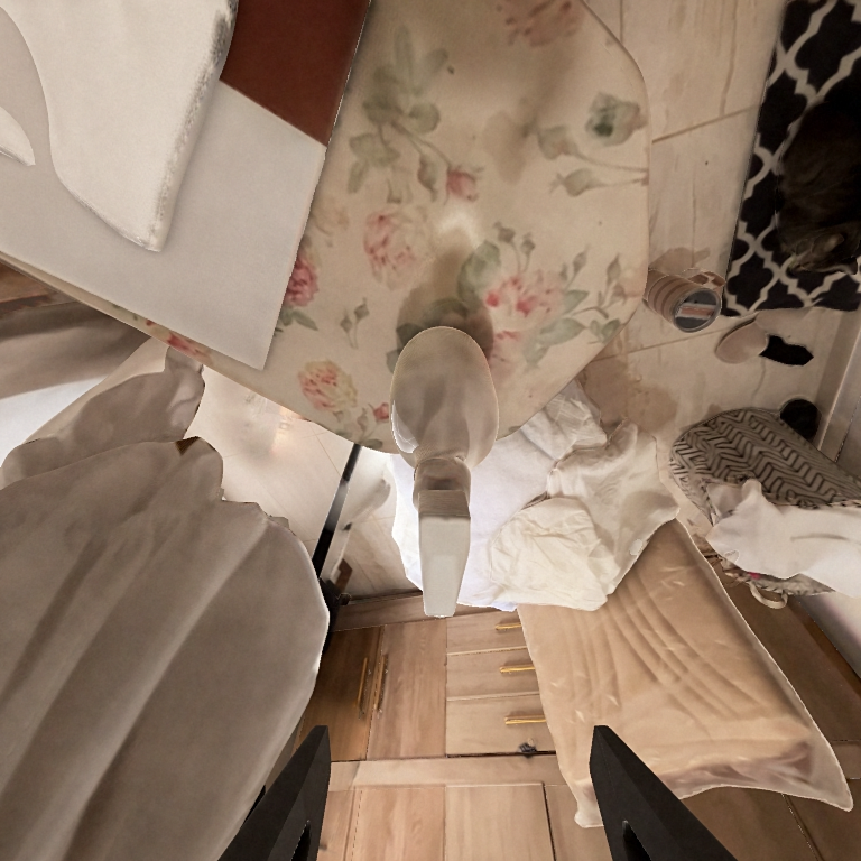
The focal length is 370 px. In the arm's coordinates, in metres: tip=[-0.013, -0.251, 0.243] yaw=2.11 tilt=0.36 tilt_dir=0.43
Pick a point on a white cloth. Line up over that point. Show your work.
White cloth: at (222, 237)
Where the gripper would land: (454, 384)
Error right in the picture ≈ -0.179 m
Error up in the picture ≈ 0.069 m
Picture right, in the arm's axes = (cos(yaw), sin(yaw)) = (cos(2.11), sin(2.11)) = (-0.513, 0.858)
Picture up, in the arm's axes = (-sin(yaw), cos(yaw)) = (-0.858, -0.513)
Move = error right × picture right + error up × picture up = -0.179 × (-0.513, 0.858) + 0.069 × (-0.858, -0.513) = (0.033, -0.189) m
Target = tip + move = (-0.013, -0.251) + (0.033, -0.189) = (0.020, -0.440) m
Distance to move = √(0.033² + (-0.189)²) = 0.192 m
Already lined up (within 0.02 m)? 0.192 ≥ 0.02, so no
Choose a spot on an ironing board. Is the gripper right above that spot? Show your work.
Ironing board: at (499, 232)
Where the gripper would land: (454, 384)
Error right in the picture ≈ 0.031 m
Error up in the picture ≈ 0.073 m
Picture right, in the arm's axes = (cos(yaw), sin(yaw)) = (cos(2.11), sin(2.11)) = (-0.513, 0.858)
Picture up, in the arm's axes = (-sin(yaw), cos(yaw)) = (-0.858, -0.513)
Move = error right × picture right + error up × picture up = 0.031 × (-0.513, 0.858) + 0.073 × (-0.858, -0.513) = (-0.079, -0.011) m
Target = tip + move = (-0.013, -0.251) + (-0.079, -0.011) = (-0.092, -0.262) m
Distance to move = √((-0.079)² + (-0.011)²) = 0.080 m
Lined up (within 0.02 m)? 0.080 ≥ 0.02, so no
